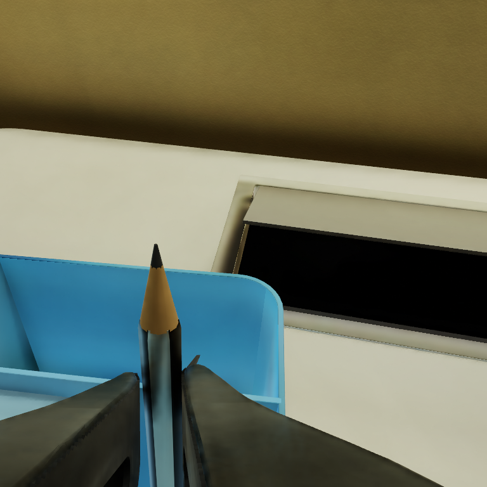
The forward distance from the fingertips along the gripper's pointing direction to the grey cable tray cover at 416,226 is 7.6 inches.
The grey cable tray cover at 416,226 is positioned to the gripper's right.
